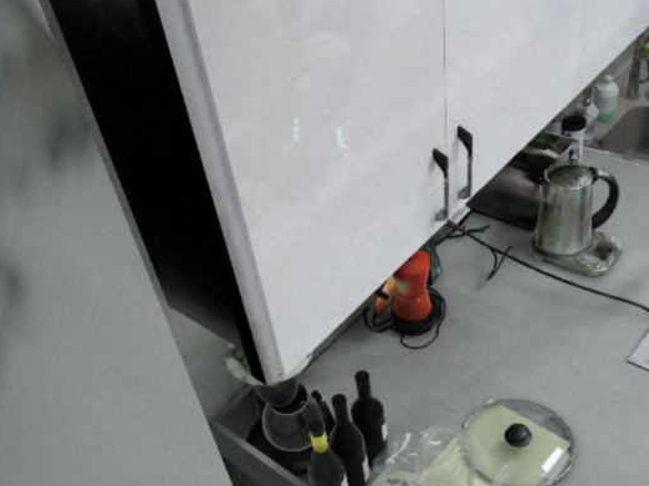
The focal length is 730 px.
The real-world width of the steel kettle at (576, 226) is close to 22 cm.
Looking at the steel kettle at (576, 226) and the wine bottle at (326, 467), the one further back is the steel kettle.
